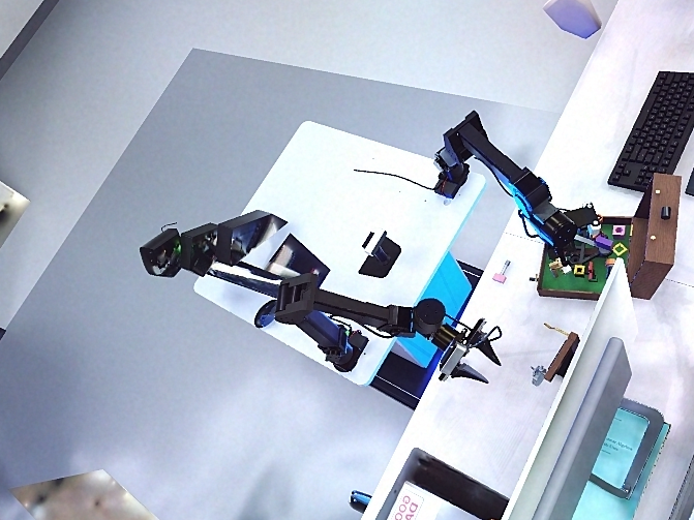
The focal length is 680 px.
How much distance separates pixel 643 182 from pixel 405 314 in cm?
68.9

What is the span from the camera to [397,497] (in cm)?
158.2

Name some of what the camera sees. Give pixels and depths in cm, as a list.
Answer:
- keyboard (650, 133): 172.1 cm
- monitor (556, 465): 112.6 cm
- hanger (560, 362): 136.3 cm

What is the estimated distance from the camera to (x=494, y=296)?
172.8cm

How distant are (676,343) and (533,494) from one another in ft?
2.09

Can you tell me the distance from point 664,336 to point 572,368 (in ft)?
1.90

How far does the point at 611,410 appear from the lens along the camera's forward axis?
1.25 metres

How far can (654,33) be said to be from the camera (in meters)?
1.89

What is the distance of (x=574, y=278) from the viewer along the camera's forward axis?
1.66 metres

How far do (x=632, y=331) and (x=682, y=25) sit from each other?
101.9cm

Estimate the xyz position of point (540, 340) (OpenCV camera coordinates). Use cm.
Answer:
(46.7, 19.5, 162.8)

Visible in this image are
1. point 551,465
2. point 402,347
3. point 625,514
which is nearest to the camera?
point 551,465

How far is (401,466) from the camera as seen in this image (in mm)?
1628

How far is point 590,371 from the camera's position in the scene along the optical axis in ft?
3.75

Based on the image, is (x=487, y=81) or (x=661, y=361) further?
(x=487, y=81)

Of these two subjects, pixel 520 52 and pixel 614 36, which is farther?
pixel 520 52

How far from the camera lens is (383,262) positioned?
1.91 m

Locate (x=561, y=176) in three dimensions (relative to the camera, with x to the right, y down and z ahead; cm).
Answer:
(57.1, -22.3, 180.5)
